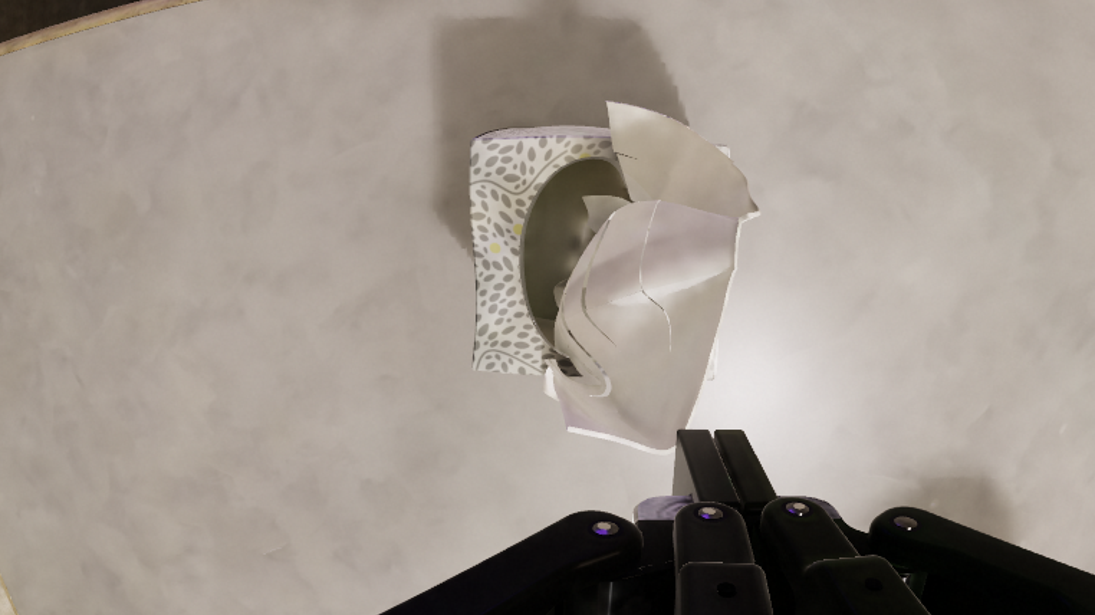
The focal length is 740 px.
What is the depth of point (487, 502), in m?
0.499
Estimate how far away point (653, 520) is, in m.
0.129
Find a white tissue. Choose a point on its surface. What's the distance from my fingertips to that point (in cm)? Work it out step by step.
Where the fingertips would meet: at (708, 469), depth ≈ 16.7 cm
White tissue: at (686, 239), depth ≈ 23.6 cm
Ahead = object depth - fingertip depth = 23.6 - 16.7 = 6.9 cm
Right of the fingertips ≈ 0.2 cm
Down from the fingertips ≈ -5.9 cm
Distance = √(ahead² + right² + down²) = √(6.9² + 0.2² + (-5.9)²) = 9.1 cm
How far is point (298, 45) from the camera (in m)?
0.418
